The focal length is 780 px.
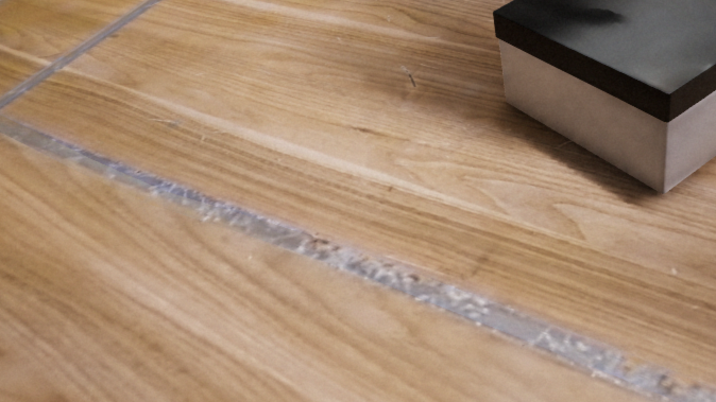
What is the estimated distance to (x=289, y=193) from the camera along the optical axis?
1.942 ft

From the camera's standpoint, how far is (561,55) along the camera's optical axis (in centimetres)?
51.9

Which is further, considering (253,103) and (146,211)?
(253,103)

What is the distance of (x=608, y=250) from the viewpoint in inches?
18.93

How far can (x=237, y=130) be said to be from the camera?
0.669 meters

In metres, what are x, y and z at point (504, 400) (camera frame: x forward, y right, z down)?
(0.421, 0.080, 0.109)

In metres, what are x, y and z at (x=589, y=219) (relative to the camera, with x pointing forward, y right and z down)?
(0.504, 0.152, 0.012)

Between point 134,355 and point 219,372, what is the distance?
2.52 inches

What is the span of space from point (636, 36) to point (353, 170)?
0.226 meters

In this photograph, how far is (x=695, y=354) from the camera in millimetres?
414

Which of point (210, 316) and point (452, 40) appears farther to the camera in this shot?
point (452, 40)

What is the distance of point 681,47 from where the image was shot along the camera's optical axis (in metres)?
0.481

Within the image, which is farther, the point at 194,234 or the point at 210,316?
the point at 194,234

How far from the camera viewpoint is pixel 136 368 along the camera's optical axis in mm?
498

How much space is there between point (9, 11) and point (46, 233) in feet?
1.518

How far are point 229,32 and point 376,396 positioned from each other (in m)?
0.481

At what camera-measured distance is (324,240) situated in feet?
1.790
